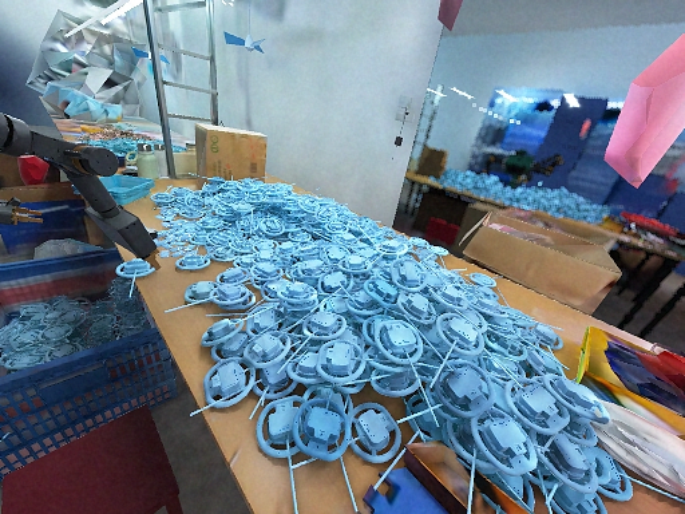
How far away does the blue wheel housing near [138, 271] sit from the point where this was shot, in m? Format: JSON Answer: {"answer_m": 0.819}
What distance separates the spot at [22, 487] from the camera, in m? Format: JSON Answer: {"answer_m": 0.599}
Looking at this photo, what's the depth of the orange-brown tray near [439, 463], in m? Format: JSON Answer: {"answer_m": 0.472}
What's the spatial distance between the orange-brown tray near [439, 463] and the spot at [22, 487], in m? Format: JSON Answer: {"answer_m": 0.924}
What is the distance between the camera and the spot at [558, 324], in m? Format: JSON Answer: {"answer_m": 0.933}
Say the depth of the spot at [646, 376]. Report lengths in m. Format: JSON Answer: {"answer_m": 0.651}
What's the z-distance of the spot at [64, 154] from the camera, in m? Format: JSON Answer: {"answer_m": 0.444}
